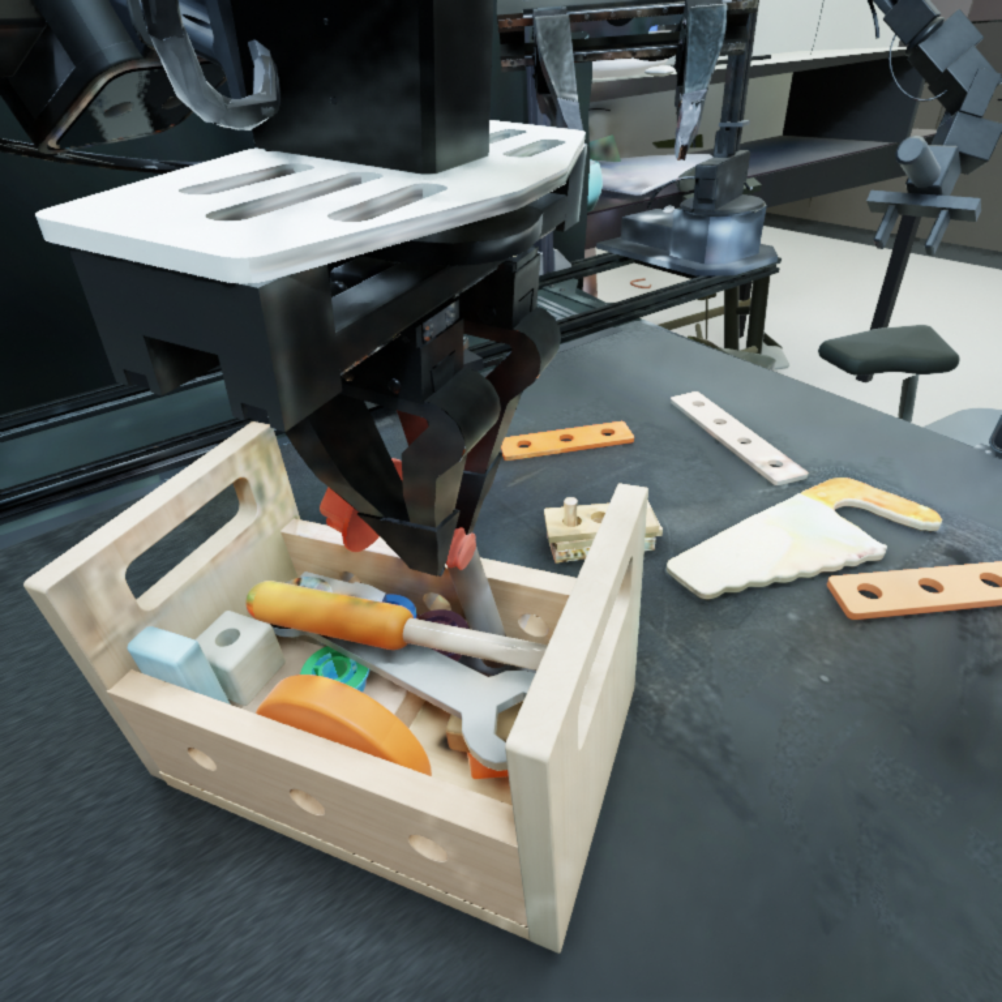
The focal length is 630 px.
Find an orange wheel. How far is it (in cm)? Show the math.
Pixel: (325, 702)
Opposite edges: (272, 689), (418, 741)
Size in pixels = √((418 − 272)² + (741 − 689)²) = 155 px
Actual size ≈ 6.0 cm
Distance = focal length × actual size ÷ size in pixels = 630 × 6.0 ÷ 155 = 24.4 cm
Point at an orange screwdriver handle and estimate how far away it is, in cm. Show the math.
Pixel: (320, 612)
Opposite edges: (391, 649), (400, 605)
Size in pixels = √((400 − 391)² + (649 − 605)²) = 45 px
Actual size ≈ 1.9 cm
Distance = focal length × actual size ÷ size in pixels = 630 × 1.9 ÷ 45 = 26.6 cm
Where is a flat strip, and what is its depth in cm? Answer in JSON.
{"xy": [898, 595], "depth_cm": 36.0}
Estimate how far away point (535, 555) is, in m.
0.419
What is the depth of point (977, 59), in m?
0.606
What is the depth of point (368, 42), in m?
0.118
